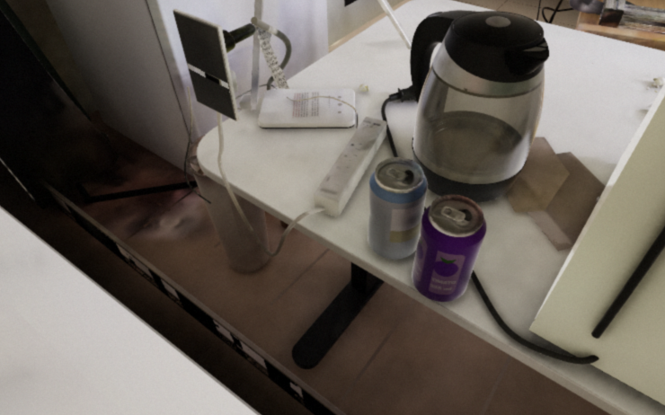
distance the blue-grey can @ (394, 234) to the black power cord @ (539, 348)	0.19 metres
the black power cord @ (539, 348) depth estimate	0.46 metres
depth to the white power strip @ (338, 182)	0.62 metres
further back: the violet can @ (448, 229) or the glass electric kettle @ (479, 141)	The glass electric kettle
the spot at (296, 409) depth from viewpoint	1.17 metres
range to the blue-grey can @ (394, 234)	0.52 metres
closest between the spot at (180, 83) and the spot at (500, 302)	The spot at (500, 302)
proximity winner the spot at (156, 328) vs the spot at (283, 108)	The spot at (283, 108)
